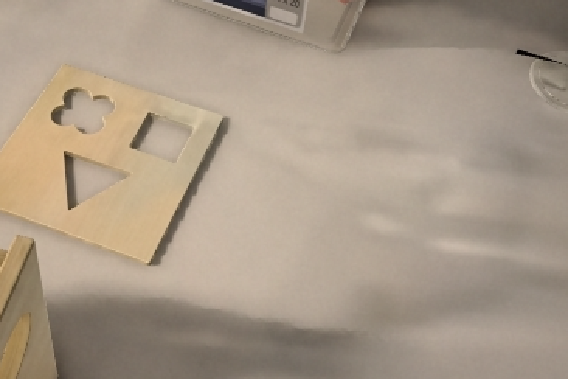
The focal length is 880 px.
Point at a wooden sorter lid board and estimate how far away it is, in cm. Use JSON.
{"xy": [41, 146], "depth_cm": 59.7}
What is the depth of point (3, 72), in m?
0.64
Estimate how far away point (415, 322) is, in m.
0.55
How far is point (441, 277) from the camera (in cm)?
57.2
